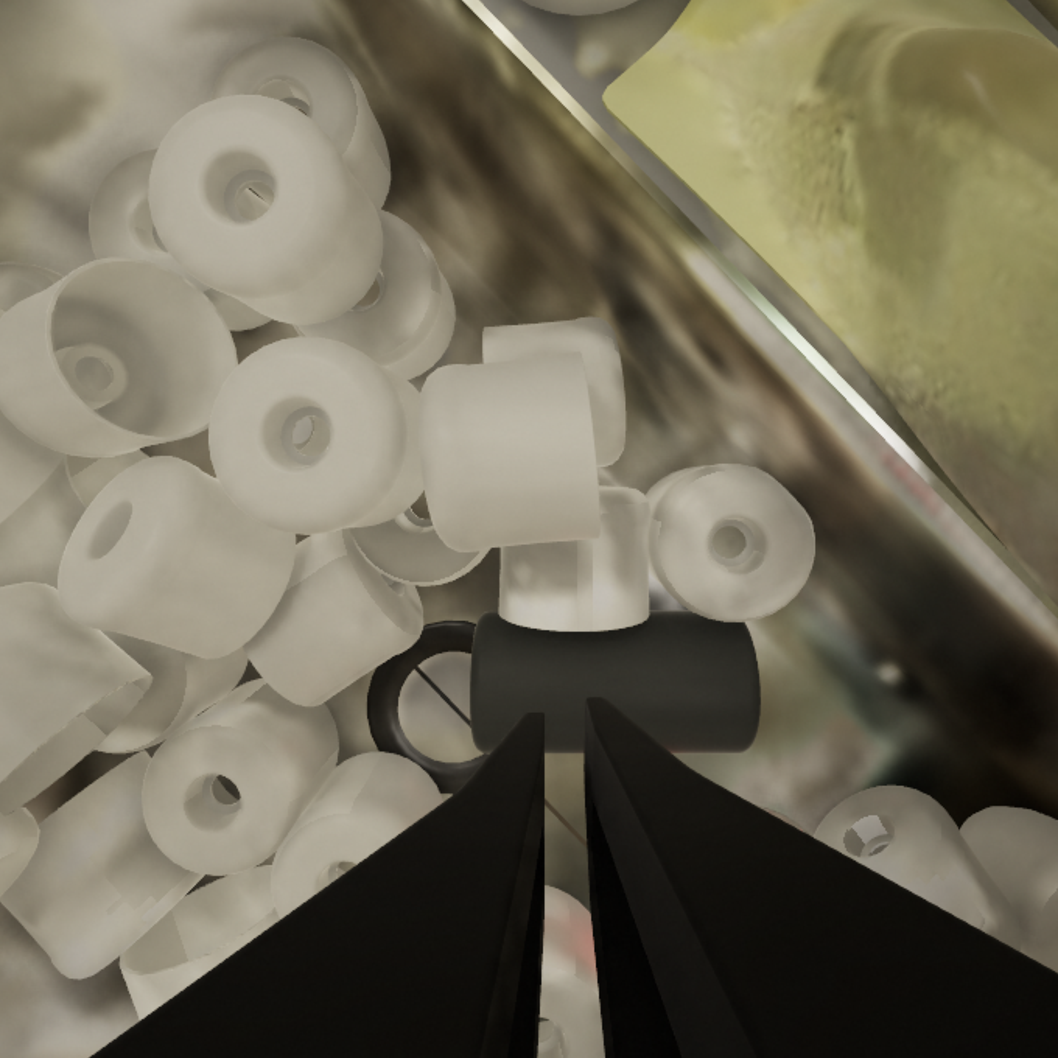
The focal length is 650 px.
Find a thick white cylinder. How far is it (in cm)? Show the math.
Position in the image: (238, 741)
Edges: (175, 731), (298, 817)
Span in the image = √((298 - 175)² + (817 - 731)²) = 150 px
Real span ≈ 5.4 cm
Distance from the camera = focal length × real span / span in the image = 650 × 5.4 / 150 = 23.4 cm
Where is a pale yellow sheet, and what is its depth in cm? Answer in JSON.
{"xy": [934, 254], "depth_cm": 12.2}
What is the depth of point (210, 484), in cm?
21.1
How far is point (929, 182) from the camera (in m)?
0.117
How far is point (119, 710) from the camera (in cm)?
23.2
